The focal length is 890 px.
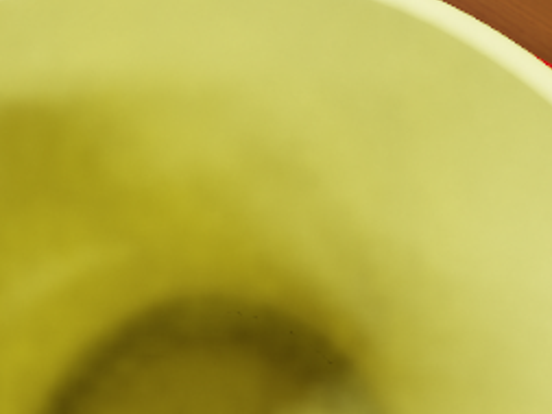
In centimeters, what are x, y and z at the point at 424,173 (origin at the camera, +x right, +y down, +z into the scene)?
(1.4, -0.3, 8.3)

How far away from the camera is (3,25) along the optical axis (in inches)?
2.66

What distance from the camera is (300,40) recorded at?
0.074 metres

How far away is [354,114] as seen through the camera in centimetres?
8.1

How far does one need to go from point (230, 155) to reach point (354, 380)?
0.053m

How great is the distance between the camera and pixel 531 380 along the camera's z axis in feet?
0.283

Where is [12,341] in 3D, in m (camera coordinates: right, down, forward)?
(-0.033, 0.017, 0.112)

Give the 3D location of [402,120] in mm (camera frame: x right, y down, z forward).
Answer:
(11, -8, 79)

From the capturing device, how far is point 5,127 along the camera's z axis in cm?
7.9

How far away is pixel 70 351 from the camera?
130mm

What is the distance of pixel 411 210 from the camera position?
0.090 metres

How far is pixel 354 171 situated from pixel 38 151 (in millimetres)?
31

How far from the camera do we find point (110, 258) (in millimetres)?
114

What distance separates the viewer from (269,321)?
138mm
